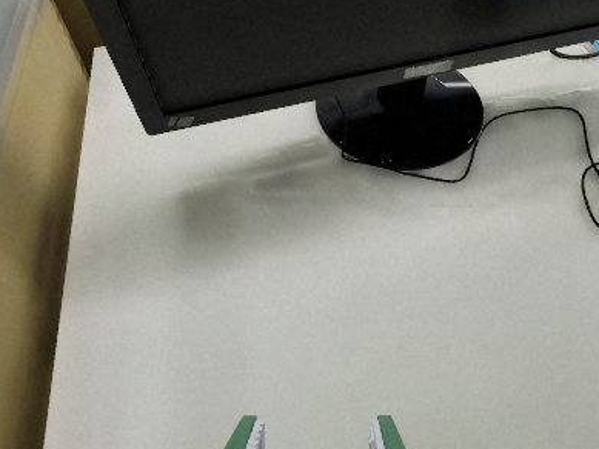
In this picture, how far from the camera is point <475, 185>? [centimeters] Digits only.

46.4

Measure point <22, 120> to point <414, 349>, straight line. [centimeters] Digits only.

45.7

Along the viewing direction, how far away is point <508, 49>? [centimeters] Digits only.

44.0

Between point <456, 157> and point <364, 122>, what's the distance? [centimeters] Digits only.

11.3

